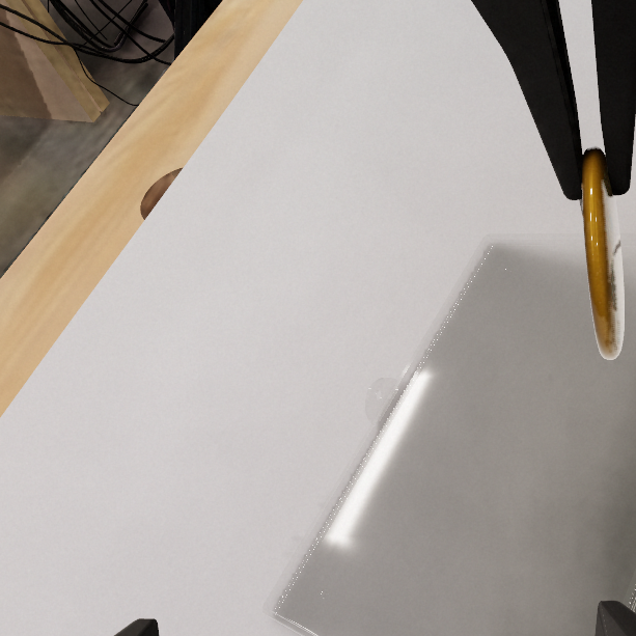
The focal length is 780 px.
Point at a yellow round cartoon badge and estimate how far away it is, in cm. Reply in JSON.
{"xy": [593, 217], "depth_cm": 14.4}
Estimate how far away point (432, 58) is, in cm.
44.9
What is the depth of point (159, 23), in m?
1.89
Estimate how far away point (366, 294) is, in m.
0.35
